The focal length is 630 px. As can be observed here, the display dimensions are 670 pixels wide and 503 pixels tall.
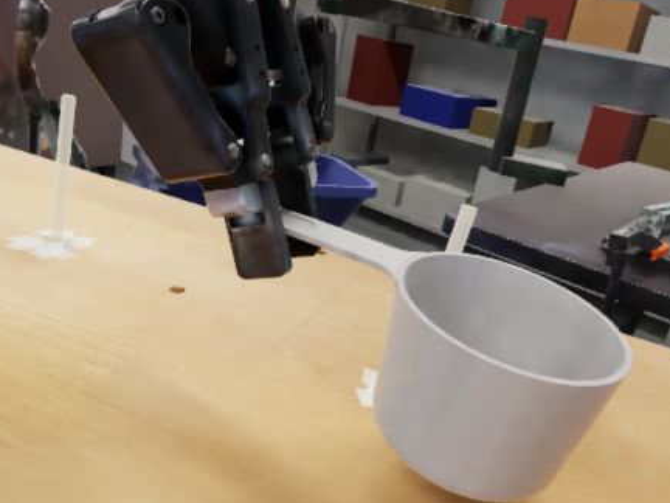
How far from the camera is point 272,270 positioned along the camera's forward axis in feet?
0.786

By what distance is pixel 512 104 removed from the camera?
0.830 meters

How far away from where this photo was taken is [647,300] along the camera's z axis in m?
0.532

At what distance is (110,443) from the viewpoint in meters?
0.251

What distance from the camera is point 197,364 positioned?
31.3cm

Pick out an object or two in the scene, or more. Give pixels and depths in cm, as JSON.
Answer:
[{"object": "white stick", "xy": [61, 171], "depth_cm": 39.7}, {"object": "grey measuring cup", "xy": [500, 348], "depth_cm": 26.8}]

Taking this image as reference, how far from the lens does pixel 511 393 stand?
0.188m

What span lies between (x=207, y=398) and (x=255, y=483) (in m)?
0.058

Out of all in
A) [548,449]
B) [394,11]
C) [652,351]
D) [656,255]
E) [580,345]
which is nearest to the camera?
[548,449]

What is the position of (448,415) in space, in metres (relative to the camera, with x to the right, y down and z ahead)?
(0.036, 0.052, 0.200)

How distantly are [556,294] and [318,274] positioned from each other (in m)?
0.218

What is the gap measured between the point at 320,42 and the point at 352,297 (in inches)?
7.48

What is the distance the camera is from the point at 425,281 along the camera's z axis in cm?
25.2

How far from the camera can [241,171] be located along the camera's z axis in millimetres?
222

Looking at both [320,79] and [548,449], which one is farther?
[320,79]

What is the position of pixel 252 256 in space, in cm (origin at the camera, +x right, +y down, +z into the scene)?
(-3.1, 0.2, 24.1)

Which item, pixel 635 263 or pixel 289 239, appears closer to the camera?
pixel 289 239

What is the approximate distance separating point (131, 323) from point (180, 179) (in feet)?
0.491
